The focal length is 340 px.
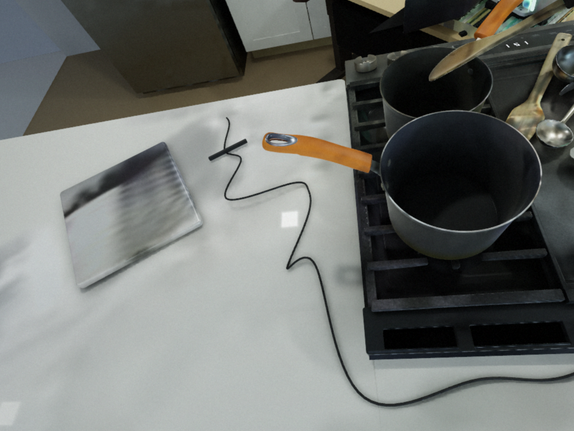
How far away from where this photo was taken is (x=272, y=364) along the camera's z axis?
0.521 meters

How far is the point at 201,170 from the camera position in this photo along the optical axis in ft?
2.465

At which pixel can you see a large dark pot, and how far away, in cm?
[477,162], 50.8 cm

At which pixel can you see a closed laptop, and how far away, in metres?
(130, 196), 0.746 metres

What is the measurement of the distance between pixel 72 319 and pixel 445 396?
638mm

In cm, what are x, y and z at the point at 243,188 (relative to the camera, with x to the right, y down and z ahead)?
(-8.6, -5.5, 69.8)

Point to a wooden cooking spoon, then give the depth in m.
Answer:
(455, 61), 0.492 m

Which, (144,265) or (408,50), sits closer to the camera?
(144,265)

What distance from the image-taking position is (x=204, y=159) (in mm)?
765

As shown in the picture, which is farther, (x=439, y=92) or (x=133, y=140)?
(x=133, y=140)

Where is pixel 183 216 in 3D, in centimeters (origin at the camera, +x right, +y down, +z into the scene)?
(-20.2, 0.0, 68.8)

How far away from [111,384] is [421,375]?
0.482 metres

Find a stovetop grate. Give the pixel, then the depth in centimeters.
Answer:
[413, 302], 47.7 centimeters

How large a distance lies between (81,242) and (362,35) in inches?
49.37

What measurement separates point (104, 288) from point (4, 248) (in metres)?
0.305

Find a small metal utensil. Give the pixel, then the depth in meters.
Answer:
(558, 135), 0.543 meters

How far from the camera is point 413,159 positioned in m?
0.531

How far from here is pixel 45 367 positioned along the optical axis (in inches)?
24.43

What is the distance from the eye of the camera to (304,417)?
476mm

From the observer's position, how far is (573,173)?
1.665ft

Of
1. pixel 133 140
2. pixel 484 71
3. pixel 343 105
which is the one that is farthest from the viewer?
pixel 133 140

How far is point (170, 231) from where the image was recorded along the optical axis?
67.8 cm
